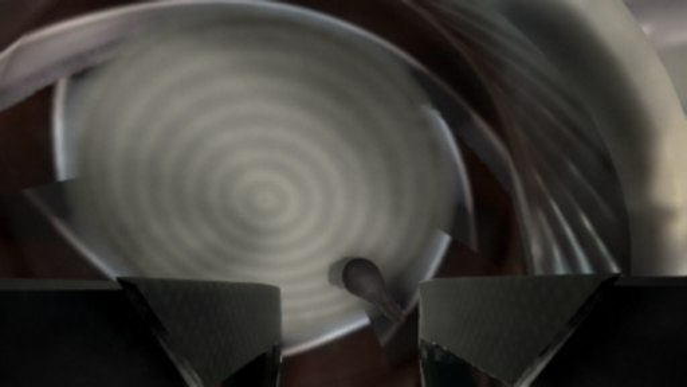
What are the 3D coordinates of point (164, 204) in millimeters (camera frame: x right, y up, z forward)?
(-55, -3, 140)

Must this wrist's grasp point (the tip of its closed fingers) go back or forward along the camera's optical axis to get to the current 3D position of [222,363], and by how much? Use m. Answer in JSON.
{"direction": "back", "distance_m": 0.042}

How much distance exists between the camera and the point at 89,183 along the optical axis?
0.136 m

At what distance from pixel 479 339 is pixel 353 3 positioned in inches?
3.11

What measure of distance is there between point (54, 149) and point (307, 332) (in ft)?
0.325

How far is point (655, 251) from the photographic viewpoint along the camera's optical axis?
7.7cm

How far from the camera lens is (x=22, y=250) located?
0.130 meters

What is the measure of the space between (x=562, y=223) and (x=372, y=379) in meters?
0.088

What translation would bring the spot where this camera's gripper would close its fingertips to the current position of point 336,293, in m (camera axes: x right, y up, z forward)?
(-0.004, -0.010, 0.076)

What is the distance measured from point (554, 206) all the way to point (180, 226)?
0.107m

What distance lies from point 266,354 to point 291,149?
6.8 centimetres

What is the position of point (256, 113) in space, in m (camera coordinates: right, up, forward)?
(-0.024, 0.022, 0.125)

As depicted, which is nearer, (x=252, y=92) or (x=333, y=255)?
(x=252, y=92)

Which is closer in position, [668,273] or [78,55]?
[668,273]

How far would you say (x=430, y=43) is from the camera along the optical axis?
102 mm

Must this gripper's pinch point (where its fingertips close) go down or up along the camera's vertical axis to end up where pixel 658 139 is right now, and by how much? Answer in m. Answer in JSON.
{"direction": "up", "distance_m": 0.033}

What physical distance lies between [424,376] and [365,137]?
0.236 ft

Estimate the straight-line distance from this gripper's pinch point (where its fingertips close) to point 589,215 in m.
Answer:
0.050

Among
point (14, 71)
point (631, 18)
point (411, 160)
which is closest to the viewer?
point (631, 18)

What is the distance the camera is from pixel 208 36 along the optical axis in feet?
0.374

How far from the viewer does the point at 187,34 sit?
114 mm

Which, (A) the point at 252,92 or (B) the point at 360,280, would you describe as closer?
(A) the point at 252,92

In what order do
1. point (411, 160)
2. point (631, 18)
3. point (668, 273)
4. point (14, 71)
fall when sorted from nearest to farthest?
point (631, 18), point (668, 273), point (14, 71), point (411, 160)

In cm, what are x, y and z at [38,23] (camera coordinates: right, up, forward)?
(-6.5, 3.6, 9.7)

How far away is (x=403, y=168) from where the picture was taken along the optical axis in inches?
5.27

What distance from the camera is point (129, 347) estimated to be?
0.098 ft

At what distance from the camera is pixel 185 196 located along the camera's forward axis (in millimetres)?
138
